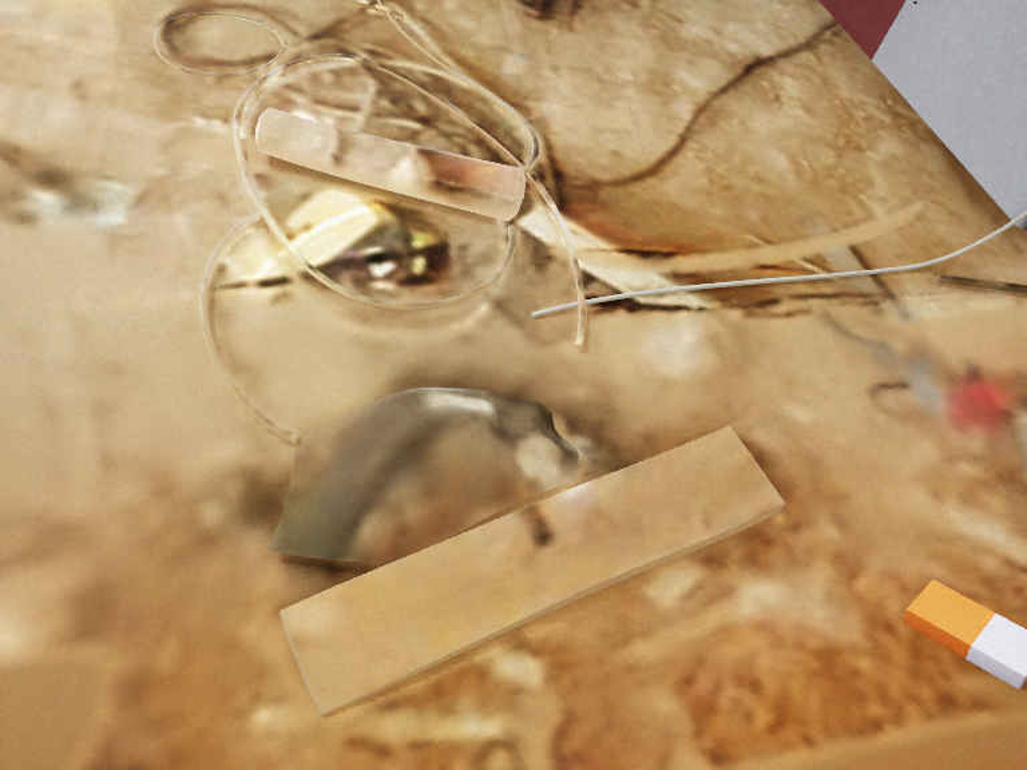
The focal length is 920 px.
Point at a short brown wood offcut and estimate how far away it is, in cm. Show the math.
Location: (476, 567)
Edge pixels: (298, 664), (755, 462)
Apparent size = sqrt((755 - 298)^2 + (664 - 462)^2) = 500 px
Physical size: about 41.5 cm
Distance = focal length * physical size / apparent size = 920 * 41.5 / 500 = 76.4 cm
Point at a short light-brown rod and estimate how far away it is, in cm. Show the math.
Location: (409, 167)
Edge pixels: (255, 130), (524, 197)
Apparent size = sqrt((524 - 255)^2 + (197 - 130)^2) = 277 px
Physical size: about 27.2 cm
Distance = focal length * physical size / apparent size = 920 * 27.2 / 277 = 90.3 cm
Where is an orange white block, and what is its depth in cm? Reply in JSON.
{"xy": [967, 616], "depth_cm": 72.6}
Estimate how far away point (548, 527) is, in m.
0.744
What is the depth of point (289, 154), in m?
0.919
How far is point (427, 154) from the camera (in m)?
0.922
